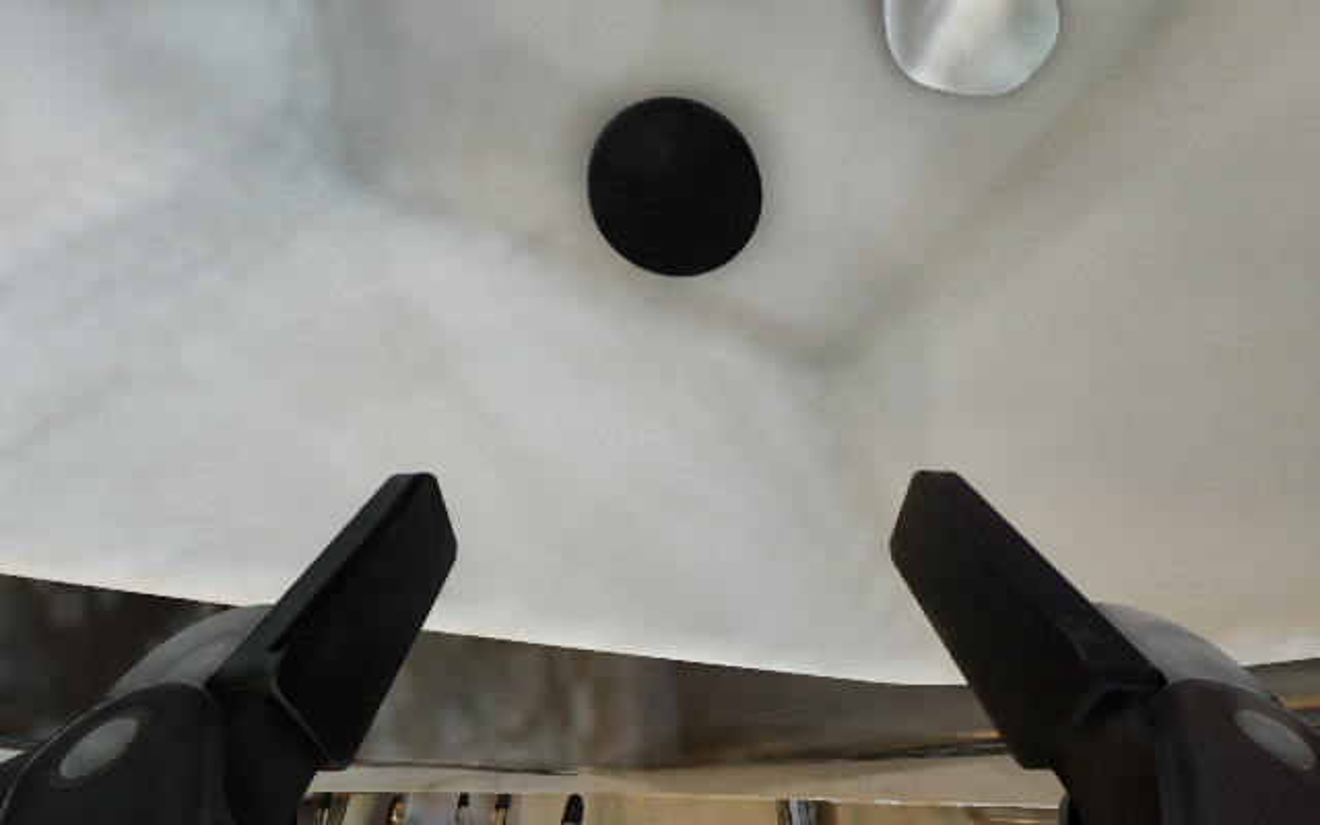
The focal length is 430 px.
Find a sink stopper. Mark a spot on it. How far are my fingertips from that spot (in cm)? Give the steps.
Where the fingertips would meet: at (671, 469), depth ~ 9.4 cm
Sink stopper: at (689, 161), depth ~ 16.6 cm
Ahead = object depth - fingertip depth = 16.6 - 9.4 = 7.2 cm
Right of the fingertips ~ 0.9 cm
Down from the fingertips ~ -10.8 cm
Straight-line distance = sqrt(ahead**2 + right**2 + down**2) = sqrt(7.2**2 + 0.9**2 + (-10.8)**2) = 13.0 cm
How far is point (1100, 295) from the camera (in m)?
0.159
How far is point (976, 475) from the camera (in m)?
0.187
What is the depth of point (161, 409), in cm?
11.8
